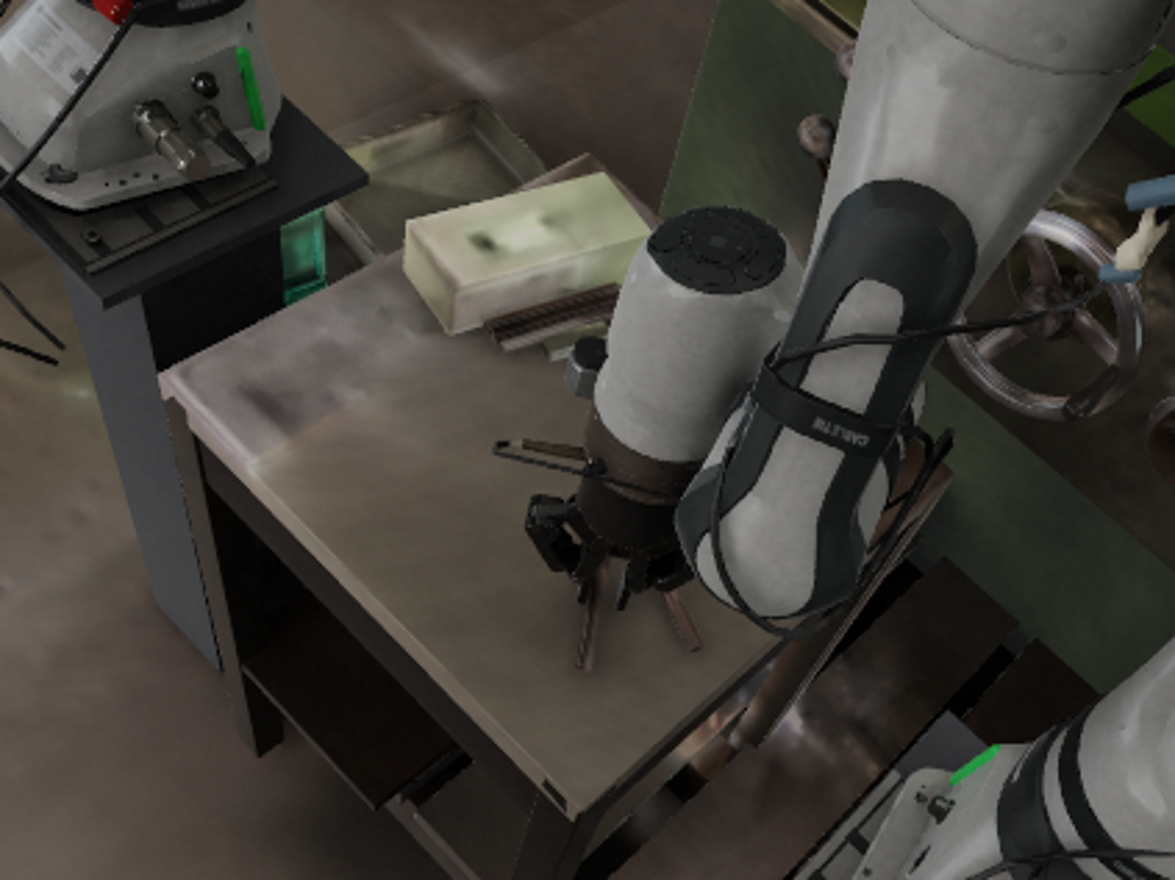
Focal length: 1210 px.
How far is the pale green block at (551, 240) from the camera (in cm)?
103.6
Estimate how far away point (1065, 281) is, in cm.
110.4
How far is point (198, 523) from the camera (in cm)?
108.9
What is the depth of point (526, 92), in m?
2.246
